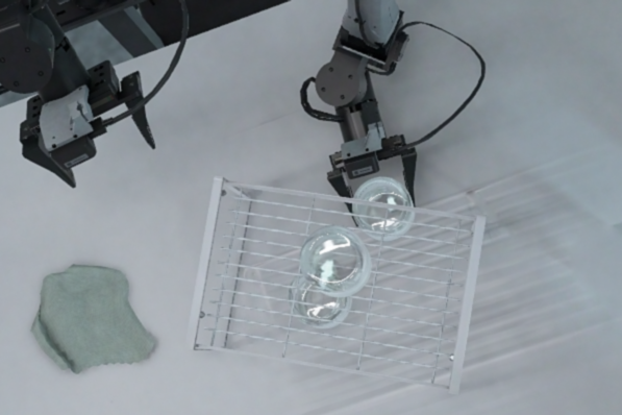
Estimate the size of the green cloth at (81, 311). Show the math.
Physical span: about 14.4 cm
Endpoints: (64, 271), (105, 364)
Apparent span = sqrt((105 - 64)^2 + (364 - 271)^2) = 102 px
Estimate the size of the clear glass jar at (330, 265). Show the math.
Physical span: about 7.7 cm
Endpoints: (311, 285), (359, 237)
Apparent span = sqrt((359 - 311)^2 + (285 - 237)^2) = 68 px
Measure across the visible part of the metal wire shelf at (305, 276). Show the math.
Physical span: about 33.8 cm
Endpoints: (200, 259), (471, 304)
Apparent span = sqrt((471 - 200)^2 + (304 - 259)^2) = 275 px
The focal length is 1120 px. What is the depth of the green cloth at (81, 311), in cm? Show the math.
Depth = focal length * physical span / apparent span = 1120 * 14.4 / 102 = 158.1 cm
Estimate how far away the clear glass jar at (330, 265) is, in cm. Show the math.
Depth = focal length * physical span / apparent span = 1120 * 7.7 / 68 = 126.8 cm
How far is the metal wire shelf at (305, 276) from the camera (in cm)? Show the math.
Depth = focal length * physical span / apparent span = 1120 * 33.8 / 275 = 137.7 cm
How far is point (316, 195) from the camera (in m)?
1.392
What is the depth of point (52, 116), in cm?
114.1
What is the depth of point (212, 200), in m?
1.391
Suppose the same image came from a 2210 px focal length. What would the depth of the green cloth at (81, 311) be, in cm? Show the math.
Depth = focal length * physical span / apparent span = 2210 * 14.4 / 102 = 312.0 cm
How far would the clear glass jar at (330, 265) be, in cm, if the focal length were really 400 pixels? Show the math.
Depth = focal length * physical span / apparent span = 400 * 7.7 / 68 = 45.3 cm
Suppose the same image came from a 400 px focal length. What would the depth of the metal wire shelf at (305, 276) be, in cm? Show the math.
Depth = focal length * physical span / apparent span = 400 * 33.8 / 275 = 49.2 cm
